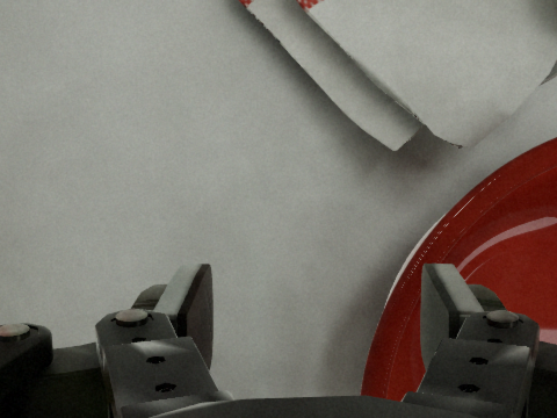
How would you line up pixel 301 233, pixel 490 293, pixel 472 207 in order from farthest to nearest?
pixel 301 233 → pixel 472 207 → pixel 490 293

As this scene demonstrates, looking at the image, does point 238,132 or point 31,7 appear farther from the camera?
point 238,132

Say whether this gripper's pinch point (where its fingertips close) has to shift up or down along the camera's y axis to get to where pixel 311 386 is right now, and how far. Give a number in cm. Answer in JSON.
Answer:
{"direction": "down", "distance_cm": 4.1}

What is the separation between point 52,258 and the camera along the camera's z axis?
264 millimetres

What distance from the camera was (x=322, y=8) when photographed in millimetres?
241

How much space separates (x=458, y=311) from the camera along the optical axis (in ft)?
0.48

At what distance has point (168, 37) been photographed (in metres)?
0.26

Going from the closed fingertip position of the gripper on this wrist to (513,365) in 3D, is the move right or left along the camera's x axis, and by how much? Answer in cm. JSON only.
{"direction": "right", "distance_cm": 2.2}

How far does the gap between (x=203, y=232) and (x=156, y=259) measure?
1.7 cm

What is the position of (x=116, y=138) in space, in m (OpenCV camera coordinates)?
(-0.050, -0.022, 0.261)

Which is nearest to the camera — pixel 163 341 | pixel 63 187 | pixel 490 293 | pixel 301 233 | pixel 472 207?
pixel 163 341

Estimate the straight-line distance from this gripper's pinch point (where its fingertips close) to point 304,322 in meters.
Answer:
0.10

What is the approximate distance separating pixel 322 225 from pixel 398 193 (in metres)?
0.03

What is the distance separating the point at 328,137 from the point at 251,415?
23.3 centimetres

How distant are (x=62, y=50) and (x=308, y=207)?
92mm

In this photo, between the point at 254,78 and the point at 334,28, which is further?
the point at 254,78

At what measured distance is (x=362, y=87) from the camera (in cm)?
25.4

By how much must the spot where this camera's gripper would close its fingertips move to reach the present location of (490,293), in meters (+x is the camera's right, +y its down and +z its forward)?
(0.034, -0.004, -0.019)

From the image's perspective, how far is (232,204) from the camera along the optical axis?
0.903 ft

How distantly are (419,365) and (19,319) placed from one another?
137 millimetres

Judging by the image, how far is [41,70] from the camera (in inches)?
9.88

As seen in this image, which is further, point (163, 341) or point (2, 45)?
point (2, 45)

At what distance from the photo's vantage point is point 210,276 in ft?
0.60

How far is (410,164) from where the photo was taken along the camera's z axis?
28.8 centimetres

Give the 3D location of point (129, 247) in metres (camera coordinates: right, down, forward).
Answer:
(-0.047, 0.012, 0.269)

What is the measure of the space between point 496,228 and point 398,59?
88 mm

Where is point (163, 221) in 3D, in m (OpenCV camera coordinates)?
(-0.037, 0.004, 0.270)
